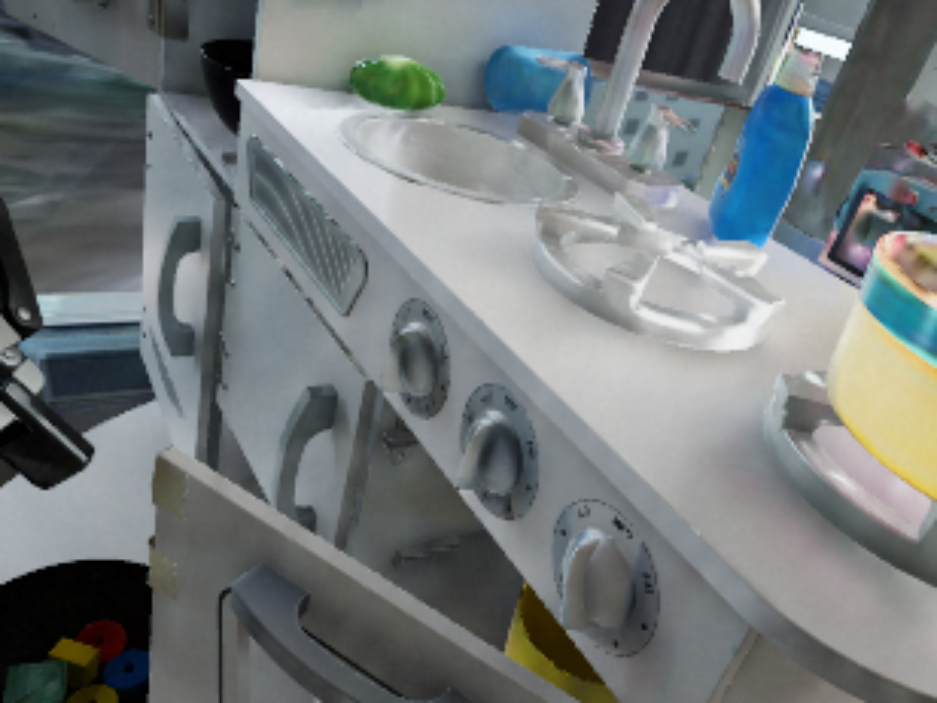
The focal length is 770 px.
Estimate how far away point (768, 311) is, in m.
0.367
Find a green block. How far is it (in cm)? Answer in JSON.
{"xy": [25, 698], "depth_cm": 54.8}
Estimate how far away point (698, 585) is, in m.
0.252
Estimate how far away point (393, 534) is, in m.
0.505
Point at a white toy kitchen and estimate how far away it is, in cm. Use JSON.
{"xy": [433, 418], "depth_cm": 37.5}
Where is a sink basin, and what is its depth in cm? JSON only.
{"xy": [430, 159], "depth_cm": 58.3}
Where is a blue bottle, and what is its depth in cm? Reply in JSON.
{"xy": [786, 120], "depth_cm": 47.8}
